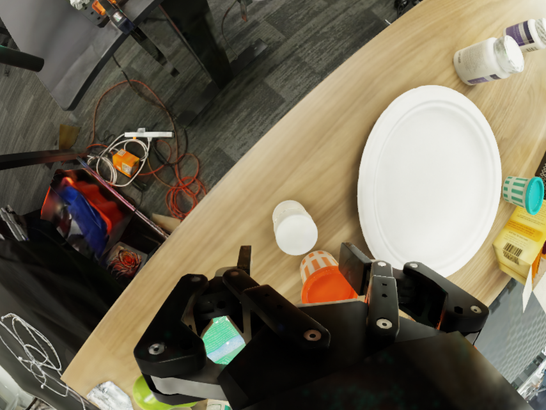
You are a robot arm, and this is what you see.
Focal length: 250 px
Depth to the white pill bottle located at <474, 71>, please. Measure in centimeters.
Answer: 18.0cm or so.
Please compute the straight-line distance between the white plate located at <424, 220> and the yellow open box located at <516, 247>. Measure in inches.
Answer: My estimate is 6.7in.
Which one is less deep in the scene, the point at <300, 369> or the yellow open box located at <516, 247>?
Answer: It looks like the point at <300, 369> is nearer.
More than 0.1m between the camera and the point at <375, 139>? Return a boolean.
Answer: True
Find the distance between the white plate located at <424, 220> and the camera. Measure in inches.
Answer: 9.6in or so.
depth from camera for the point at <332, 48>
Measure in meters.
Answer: Close to 1.145m.
